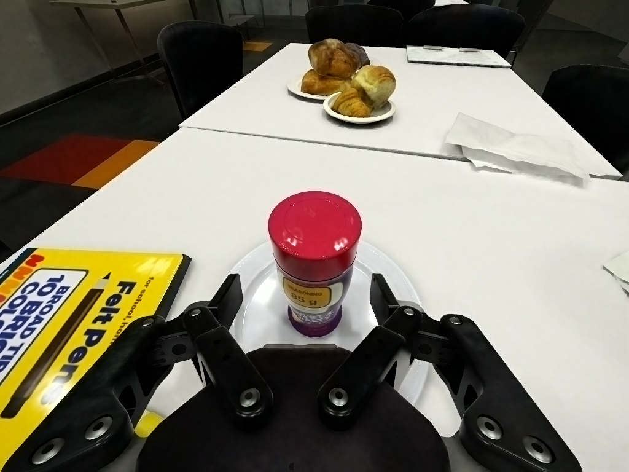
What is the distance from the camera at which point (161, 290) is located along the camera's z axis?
0.693 feet

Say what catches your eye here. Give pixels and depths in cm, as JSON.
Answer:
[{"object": "brown bread", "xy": [341, 66], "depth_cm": 51.6}, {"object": "container", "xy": [306, 309], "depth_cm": 15.0}, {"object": "white plate", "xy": [292, 83], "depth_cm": 58.6}, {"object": "white crumpled sheet", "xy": [500, 149], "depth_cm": 38.5}]

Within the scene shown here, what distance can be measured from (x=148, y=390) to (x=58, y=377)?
13.8 centimetres

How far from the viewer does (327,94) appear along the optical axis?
1.799 ft

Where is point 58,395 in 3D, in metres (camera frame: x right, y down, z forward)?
(-0.175, 0.109, 0.160)

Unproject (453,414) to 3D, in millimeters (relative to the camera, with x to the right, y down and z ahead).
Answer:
(99, 127, 167)

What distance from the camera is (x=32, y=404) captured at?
15.7 cm

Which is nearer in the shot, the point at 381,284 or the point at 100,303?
the point at 381,284

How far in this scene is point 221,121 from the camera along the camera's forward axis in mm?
471

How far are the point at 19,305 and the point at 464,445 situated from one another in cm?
32.4

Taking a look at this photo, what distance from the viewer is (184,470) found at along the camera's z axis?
2.23 inches

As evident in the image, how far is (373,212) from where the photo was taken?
0.984 feet

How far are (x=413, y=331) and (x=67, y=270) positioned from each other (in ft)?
0.998

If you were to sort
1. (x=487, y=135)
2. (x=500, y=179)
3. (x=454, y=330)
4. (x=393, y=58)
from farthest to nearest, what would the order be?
(x=393, y=58), (x=487, y=135), (x=500, y=179), (x=454, y=330)

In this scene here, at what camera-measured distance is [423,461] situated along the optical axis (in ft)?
0.190

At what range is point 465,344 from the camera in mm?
91

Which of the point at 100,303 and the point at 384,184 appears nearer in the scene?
the point at 100,303

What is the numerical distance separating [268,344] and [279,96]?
0.600m
